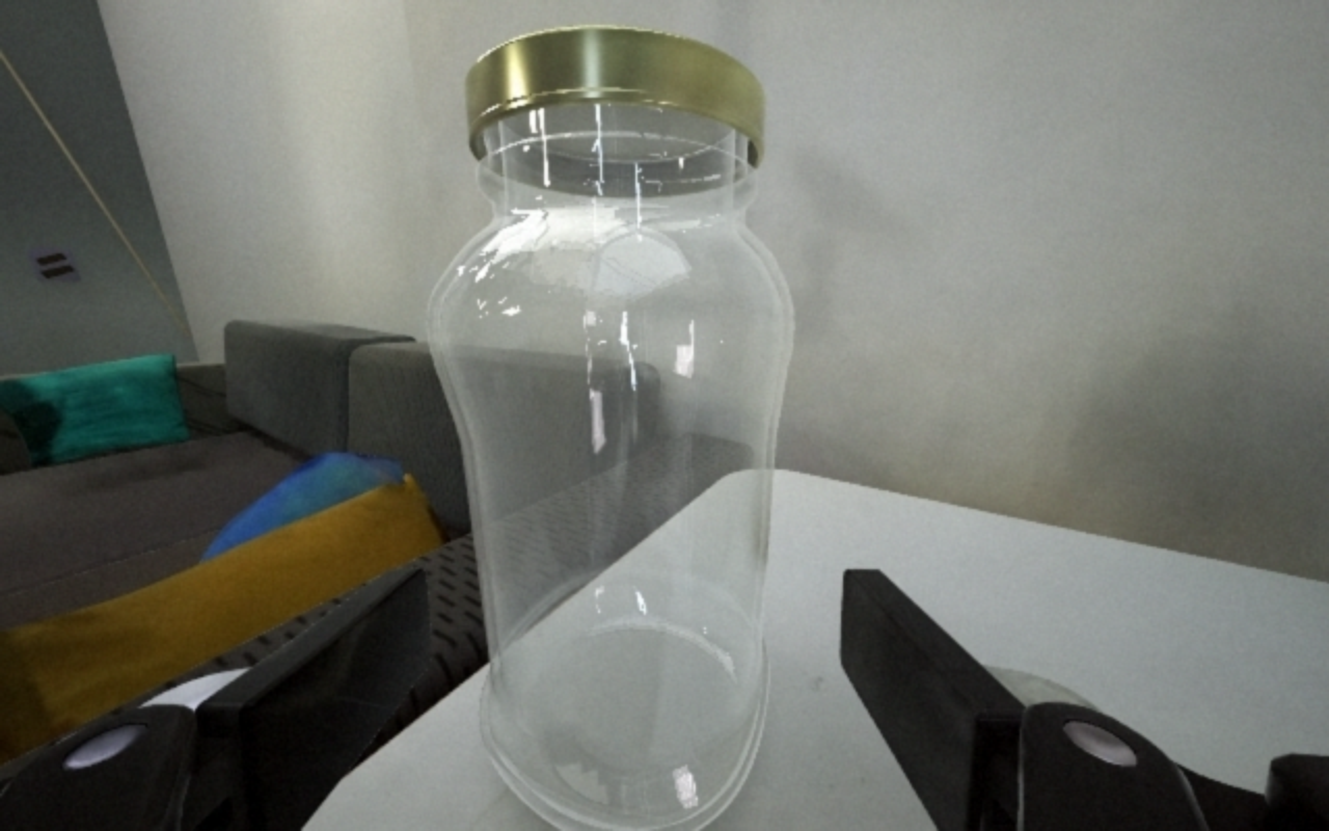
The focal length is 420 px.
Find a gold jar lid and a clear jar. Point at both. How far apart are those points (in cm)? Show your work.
Gold jar lid: at (540, 59), depth ≈ 6.8 cm
Clear jar: at (624, 584), depth ≈ 8.2 cm
Gap across the image ≈ 9.1 cm
Depth gap = 8.2 − 6.8 = 1.4 cm
Total distance = √(gap across the image² + depth gap²) = √(9.1² + 1.4²) = 9.2 cm
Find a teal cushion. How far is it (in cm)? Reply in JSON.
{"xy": [88, 397], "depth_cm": 86.5}
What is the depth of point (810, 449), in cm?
54.2
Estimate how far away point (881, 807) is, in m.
0.115
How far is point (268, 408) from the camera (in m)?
1.034
